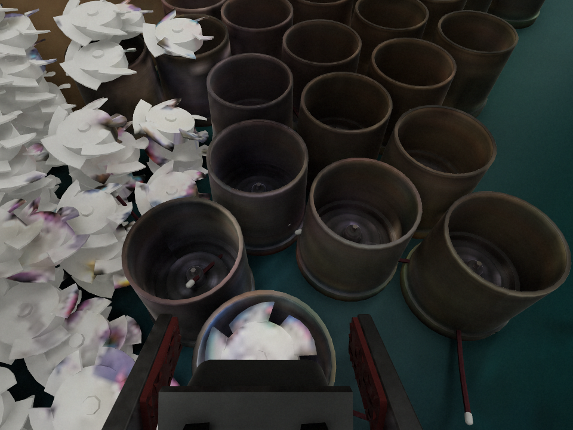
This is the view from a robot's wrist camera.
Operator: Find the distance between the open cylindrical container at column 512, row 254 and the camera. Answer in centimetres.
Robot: 21
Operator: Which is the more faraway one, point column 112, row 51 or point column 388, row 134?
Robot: point column 388, row 134
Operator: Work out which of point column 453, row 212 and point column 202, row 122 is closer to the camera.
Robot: point column 453, row 212
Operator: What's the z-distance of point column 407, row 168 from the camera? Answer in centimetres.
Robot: 21
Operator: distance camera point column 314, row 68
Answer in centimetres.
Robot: 25
